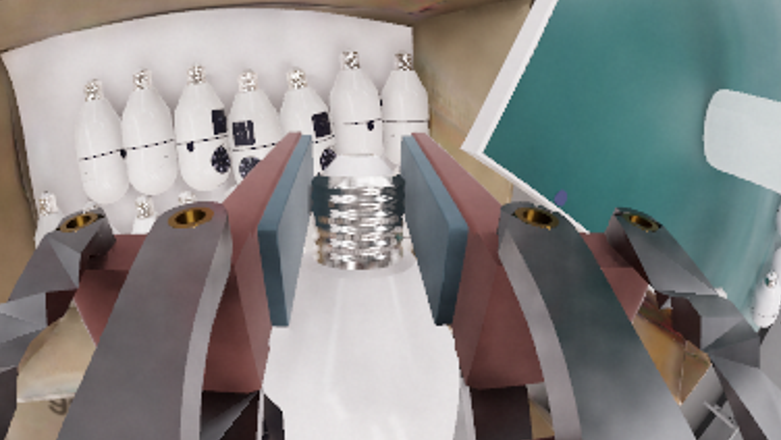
quick check: the white squeeze wash bottle near (773, 133) left or right of the tool tip
right
How much further along its pointing direction must the tool tip go to reach the level of the white squeeze wash bottle near (773, 133) (millimeters)? Digits only.
65
